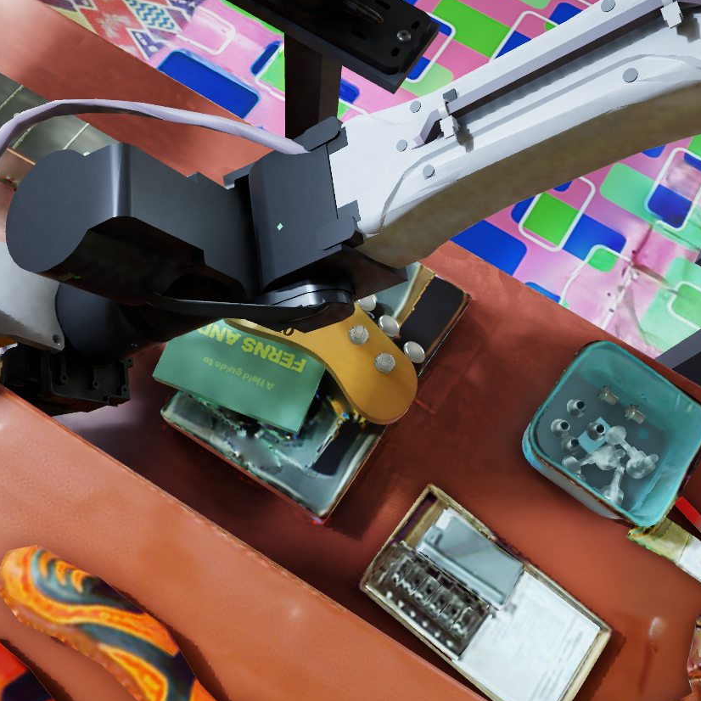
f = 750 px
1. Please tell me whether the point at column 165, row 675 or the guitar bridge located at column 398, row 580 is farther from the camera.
The guitar bridge located at column 398, row 580
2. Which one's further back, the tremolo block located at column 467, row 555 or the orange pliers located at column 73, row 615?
The tremolo block
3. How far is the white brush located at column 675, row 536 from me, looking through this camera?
53.8 cm
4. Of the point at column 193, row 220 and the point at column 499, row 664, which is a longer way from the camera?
The point at column 499, row 664
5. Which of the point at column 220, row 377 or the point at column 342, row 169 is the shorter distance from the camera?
The point at column 342, row 169
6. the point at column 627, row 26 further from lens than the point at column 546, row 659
Nope
